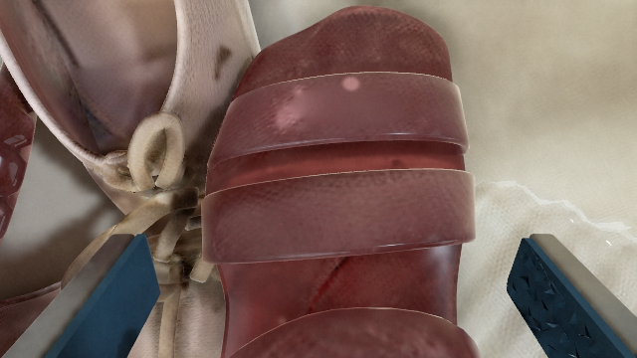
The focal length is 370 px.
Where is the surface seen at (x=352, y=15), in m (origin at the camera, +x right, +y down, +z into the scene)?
(0.011, -0.054, 0.120)

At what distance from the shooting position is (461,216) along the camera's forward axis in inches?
3.23

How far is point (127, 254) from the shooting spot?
85mm

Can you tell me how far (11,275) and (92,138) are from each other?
0.269 feet

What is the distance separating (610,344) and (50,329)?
0.10m

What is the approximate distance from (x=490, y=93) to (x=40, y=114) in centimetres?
15.4

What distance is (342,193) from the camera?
0.08 m

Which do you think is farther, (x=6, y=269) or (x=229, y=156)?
(x=6, y=269)

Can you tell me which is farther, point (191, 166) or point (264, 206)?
point (191, 166)

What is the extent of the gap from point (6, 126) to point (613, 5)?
179 millimetres

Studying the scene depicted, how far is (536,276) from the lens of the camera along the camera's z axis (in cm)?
8.5

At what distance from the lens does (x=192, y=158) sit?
12.8 cm

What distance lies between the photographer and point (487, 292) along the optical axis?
144 mm

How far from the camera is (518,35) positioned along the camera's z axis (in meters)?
0.13

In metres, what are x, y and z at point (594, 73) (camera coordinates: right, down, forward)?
(0.093, -0.036, 0.123)

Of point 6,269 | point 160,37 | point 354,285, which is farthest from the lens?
point 6,269

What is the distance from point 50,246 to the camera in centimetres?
17.4
